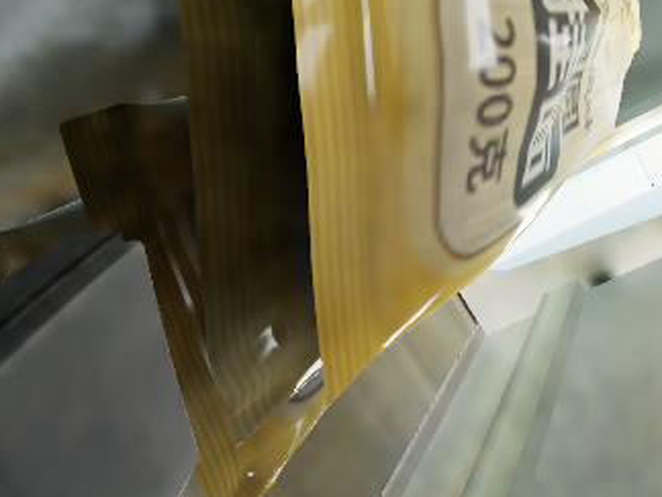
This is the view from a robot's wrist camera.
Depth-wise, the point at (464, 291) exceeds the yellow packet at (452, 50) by 72.8 cm.
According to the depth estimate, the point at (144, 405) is 6.8 cm from the camera.
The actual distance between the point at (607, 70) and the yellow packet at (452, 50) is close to 10.6 cm.
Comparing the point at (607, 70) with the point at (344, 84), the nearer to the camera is the point at (344, 84).
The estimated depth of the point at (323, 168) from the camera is 9.8 cm.
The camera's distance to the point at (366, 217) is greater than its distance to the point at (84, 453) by 5.5 cm.
